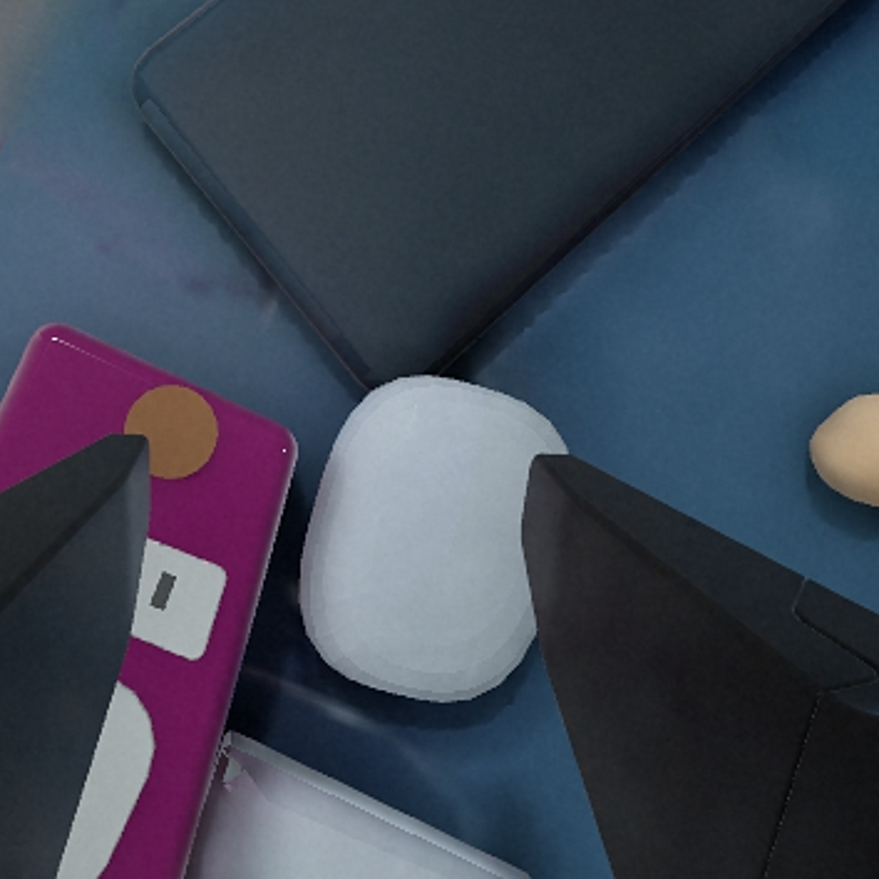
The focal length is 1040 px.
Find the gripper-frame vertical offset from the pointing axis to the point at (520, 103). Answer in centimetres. Up 2.5cm
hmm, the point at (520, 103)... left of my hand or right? Right
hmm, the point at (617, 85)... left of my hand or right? Right
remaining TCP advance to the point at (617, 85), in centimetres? 11.9cm
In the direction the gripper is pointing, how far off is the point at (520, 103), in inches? 4.6in
